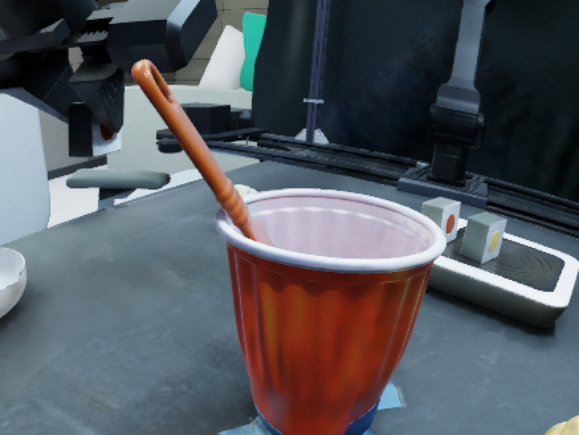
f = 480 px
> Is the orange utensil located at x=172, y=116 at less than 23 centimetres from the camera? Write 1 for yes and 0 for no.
1
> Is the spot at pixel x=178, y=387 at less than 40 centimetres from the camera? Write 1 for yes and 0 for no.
1
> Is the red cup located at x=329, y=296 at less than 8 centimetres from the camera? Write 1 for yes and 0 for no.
0
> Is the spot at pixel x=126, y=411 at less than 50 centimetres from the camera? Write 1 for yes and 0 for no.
1
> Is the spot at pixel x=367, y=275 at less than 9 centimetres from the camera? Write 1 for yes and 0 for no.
0
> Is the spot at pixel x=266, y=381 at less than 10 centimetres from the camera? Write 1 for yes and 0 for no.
0
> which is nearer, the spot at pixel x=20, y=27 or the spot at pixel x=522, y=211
spot at pixel x=20, y=27
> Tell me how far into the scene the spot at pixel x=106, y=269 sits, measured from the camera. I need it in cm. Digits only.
40.5
